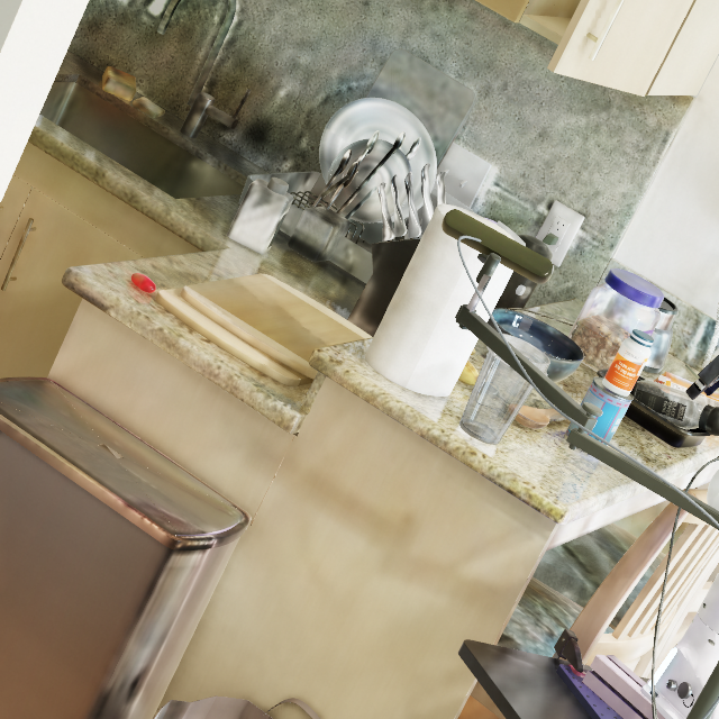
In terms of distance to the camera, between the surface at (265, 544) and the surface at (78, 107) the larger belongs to the surface at (78, 107).
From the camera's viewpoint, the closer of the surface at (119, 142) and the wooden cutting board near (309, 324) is the wooden cutting board near (309, 324).
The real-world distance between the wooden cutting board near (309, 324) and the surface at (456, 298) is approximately 1.6 feet.
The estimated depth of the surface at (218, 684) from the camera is 14.3 feet.
